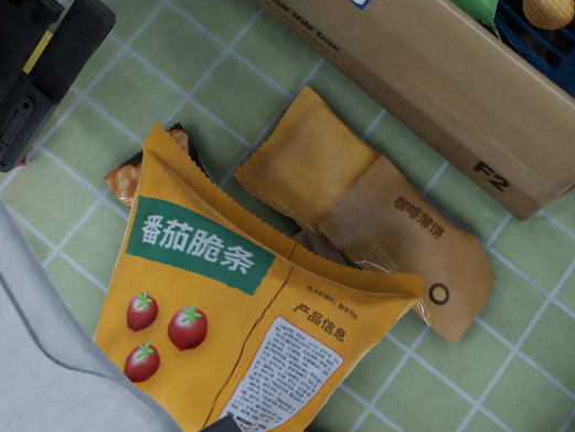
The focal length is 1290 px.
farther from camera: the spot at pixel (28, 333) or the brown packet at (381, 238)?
the brown packet at (381, 238)
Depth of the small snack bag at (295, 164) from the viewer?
around 743 mm
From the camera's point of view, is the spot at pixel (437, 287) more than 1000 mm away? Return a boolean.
false
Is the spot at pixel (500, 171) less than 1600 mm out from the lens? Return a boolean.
true
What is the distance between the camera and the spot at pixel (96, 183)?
around 732 mm
